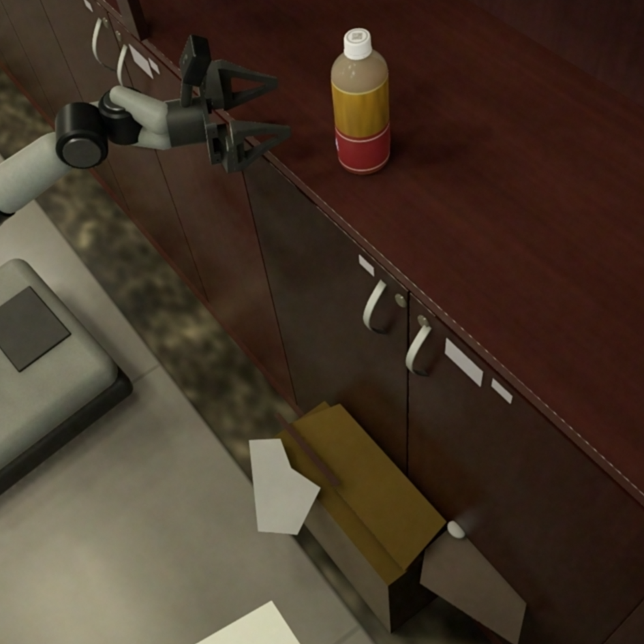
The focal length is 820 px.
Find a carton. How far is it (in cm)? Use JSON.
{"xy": [364, 523], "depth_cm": 140.7}
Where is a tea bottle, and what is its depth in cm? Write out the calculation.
Location: (358, 136)
Edge pixels: (334, 114), (389, 110)
Size in pixels = sqrt((389 - 334)**2 + (114 - 110)**2) = 55 px
Physical size ~ 6.4 cm
Distance = focal length * physical size / size in pixels = 820 * 6.4 / 55 = 95.4 cm
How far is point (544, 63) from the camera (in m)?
1.095
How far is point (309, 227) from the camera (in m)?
1.124
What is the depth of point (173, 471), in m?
1.916
